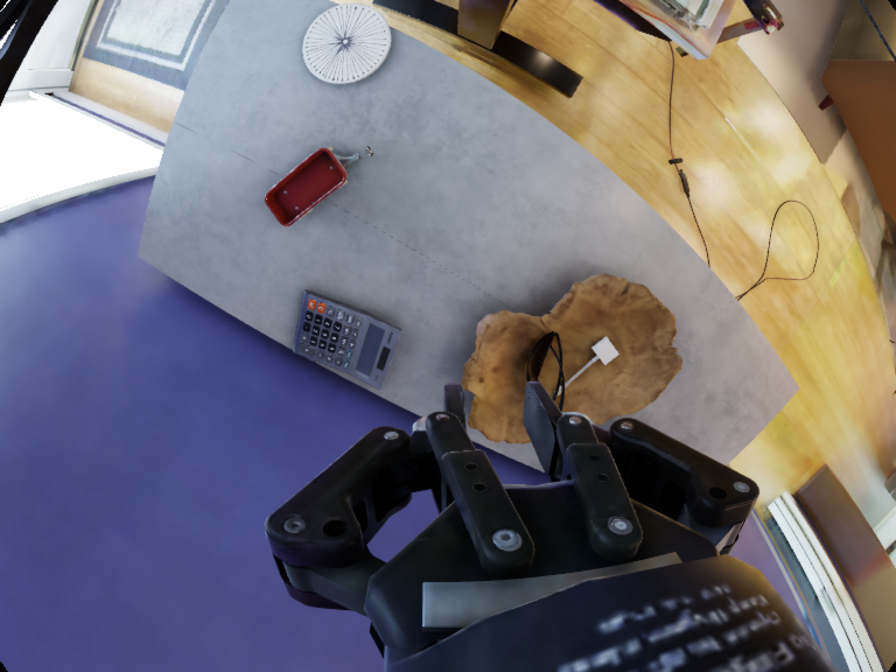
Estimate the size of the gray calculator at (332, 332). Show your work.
Actual span ≈ 14.0 cm
Opposite edges: (298, 317), (391, 358)
Span in the image = sqrt((391 - 298)^2 + (358 - 317)^2) = 102 px
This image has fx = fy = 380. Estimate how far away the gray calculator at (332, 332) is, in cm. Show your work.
Distance from the camera = focal length * actual span / span in the image = 380 * 14.0 / 102 = 52.2 cm
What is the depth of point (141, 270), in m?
0.498
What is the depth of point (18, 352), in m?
0.249
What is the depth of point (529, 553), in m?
0.066
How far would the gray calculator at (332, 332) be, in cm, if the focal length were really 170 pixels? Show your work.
Distance from the camera = focal length * actual span / span in the image = 170 * 14.0 / 102 = 23.3 cm
